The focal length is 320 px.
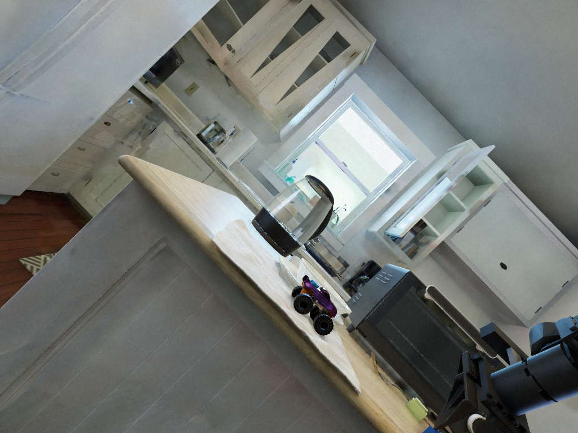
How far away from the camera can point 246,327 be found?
1.431 feet

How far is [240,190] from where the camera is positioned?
201.0cm

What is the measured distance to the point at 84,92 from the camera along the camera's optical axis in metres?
1.394

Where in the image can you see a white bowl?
[326, 285]

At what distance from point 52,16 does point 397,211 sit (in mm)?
2140

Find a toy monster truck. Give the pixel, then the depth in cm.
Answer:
(306, 291), 45.6 cm

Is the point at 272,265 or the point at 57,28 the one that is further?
the point at 57,28

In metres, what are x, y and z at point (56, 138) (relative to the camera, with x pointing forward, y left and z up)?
(1.481, 1.081, 0.363)

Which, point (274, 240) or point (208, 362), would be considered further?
point (274, 240)

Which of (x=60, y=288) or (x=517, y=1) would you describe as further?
(x=517, y=1)

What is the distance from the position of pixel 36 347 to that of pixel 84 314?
0.076m

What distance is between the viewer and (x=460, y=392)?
1.533 feet

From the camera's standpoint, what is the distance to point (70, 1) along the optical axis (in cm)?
105.6

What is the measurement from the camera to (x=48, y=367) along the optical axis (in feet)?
1.432

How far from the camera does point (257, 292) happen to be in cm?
40.0

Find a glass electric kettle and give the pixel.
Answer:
(307, 204)

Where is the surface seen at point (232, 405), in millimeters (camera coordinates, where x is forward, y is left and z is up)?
(437, 78, -259)

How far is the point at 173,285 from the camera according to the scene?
0.436 m

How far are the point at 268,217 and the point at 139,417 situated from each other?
0.507 meters

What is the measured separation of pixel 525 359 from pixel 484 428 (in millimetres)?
127

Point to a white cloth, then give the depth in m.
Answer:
[334, 351], 0.425 m
